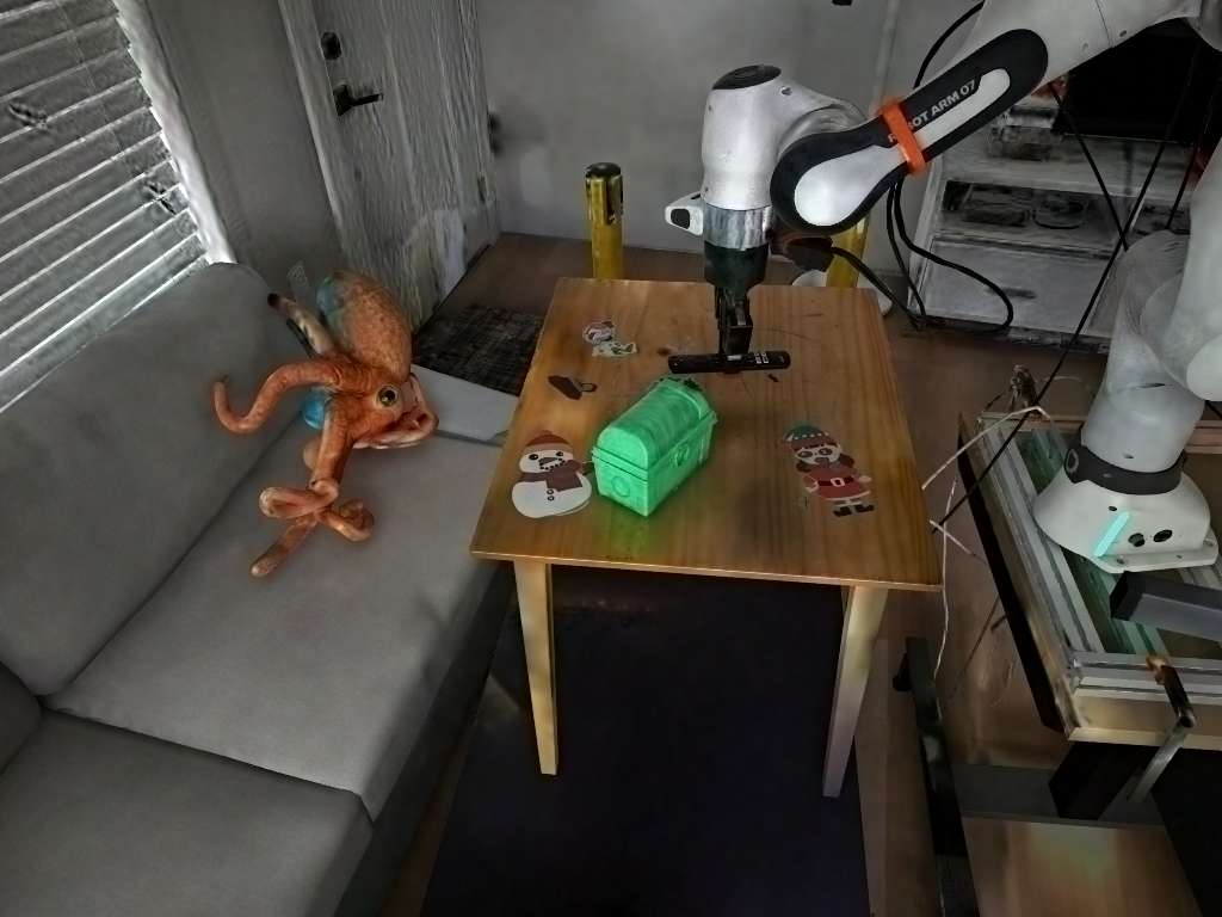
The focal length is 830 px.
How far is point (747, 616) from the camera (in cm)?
148.0
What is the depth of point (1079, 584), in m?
1.12
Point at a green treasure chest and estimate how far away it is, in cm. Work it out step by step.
Pixel: (680, 426)
Edge pixels: (603, 494), (703, 396)
Size in the image = sqrt((703 - 603)**2 + (494 - 396)**2) = 140 px
Real size ~ 15.9 cm
Distance = focal length * real size / size in the image = 830 * 15.9 / 140 = 94.3 cm
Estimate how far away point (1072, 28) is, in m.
0.73
